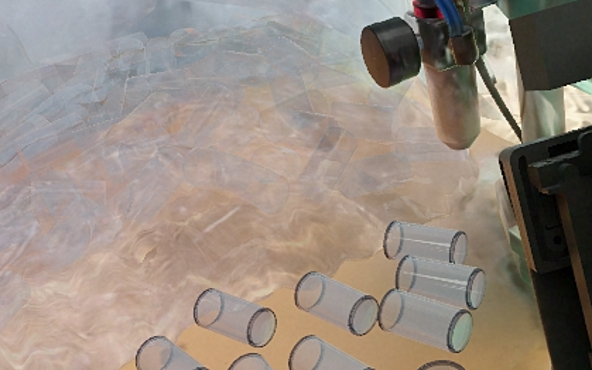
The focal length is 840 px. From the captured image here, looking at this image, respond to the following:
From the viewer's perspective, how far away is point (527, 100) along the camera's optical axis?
577 millimetres

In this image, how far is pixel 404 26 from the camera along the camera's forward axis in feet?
1.70

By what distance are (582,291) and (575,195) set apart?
3.8 cm

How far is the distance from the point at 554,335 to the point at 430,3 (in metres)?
0.25

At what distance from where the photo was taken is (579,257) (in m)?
0.31

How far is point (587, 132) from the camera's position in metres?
0.31

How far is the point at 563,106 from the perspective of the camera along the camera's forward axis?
581mm

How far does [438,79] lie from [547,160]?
9.18 inches

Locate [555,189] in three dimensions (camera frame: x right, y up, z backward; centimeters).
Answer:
(9.5, -0.2, -30.5)

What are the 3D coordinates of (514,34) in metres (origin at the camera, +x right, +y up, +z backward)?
(0.075, 0.051, -0.288)

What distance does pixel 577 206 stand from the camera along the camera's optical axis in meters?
0.31

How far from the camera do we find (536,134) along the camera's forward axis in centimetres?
58.7

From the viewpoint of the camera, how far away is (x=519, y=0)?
48.1cm
